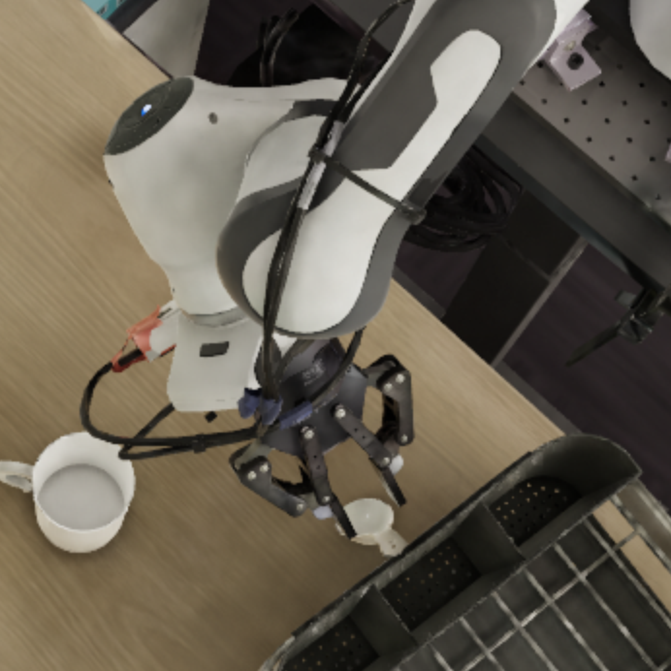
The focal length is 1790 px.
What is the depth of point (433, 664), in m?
1.283
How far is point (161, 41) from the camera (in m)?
1.925
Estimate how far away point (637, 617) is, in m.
1.315
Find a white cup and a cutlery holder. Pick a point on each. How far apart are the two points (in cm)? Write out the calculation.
White cup: at (82, 479), depth ≈ 133.8 cm
Cutlery holder: at (590, 464), depth ≈ 128.4 cm
Gap in the image plane ≈ 36.9 cm
Depth gap = 133.8 - 128.4 = 5.4 cm
Distance = sqrt(gap in the image plane^2 + depth gap^2) = sqrt(36.9^2 + 5.4^2) = 37.3 cm
